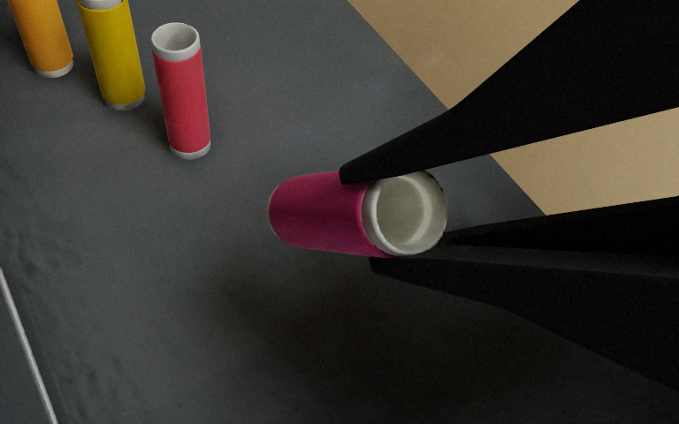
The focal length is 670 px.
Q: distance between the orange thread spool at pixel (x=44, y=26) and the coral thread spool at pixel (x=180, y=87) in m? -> 0.079 m
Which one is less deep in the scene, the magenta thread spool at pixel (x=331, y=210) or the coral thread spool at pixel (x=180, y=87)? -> The magenta thread spool
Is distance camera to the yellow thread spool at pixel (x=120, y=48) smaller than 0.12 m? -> No
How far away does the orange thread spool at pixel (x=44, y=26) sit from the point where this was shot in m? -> 0.281 m
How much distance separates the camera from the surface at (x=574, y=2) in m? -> 1.637 m
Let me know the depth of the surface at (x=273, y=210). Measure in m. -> 0.165 m
